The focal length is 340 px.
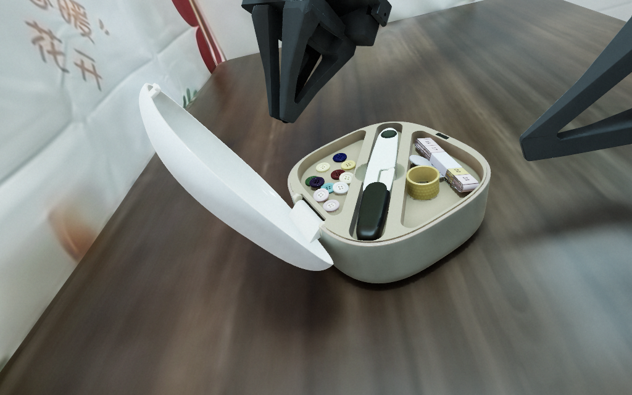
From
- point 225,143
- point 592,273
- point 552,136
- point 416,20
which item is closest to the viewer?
point 552,136

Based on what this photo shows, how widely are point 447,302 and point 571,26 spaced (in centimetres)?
46.6

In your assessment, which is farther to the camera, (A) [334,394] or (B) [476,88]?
(B) [476,88]

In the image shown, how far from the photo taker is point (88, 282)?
10.57 inches

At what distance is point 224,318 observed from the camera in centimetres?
21.5

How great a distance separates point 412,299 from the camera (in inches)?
7.74

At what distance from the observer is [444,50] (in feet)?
1.57

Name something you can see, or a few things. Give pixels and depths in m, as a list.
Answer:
- folded tape measure [424, 147]: 0.237 m
- white thread snips [384, 158]: 0.233 m
- yellow ring thimble [419, 188]: 0.203 m

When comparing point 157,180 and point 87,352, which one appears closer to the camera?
point 87,352

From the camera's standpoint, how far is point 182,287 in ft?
0.80

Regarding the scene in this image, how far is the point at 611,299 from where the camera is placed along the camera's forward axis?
17.3 cm

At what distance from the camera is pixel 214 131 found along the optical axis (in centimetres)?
43.8

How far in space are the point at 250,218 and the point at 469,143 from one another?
0.802 ft

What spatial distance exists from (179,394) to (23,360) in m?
0.13

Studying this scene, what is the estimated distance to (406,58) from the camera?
1.590ft

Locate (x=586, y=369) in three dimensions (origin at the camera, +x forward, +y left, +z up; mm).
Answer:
(152, -122, -78)

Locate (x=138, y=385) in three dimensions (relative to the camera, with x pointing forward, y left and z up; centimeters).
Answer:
(19.3, 10.2, -10.8)

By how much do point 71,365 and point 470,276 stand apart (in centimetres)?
25.4
